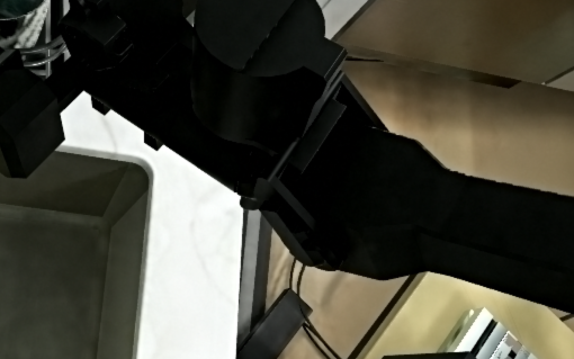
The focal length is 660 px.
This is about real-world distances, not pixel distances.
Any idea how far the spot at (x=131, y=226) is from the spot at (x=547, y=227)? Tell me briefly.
My estimate is 17 in.
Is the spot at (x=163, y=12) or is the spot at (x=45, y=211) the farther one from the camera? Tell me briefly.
I think the spot at (x=45, y=211).
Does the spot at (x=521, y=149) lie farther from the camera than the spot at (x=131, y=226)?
yes
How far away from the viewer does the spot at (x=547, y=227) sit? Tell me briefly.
It's roughly 12 in from the lens.
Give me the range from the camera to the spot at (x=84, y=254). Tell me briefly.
29 in, roughly.
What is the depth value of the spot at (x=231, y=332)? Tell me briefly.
I'd say 22 in.
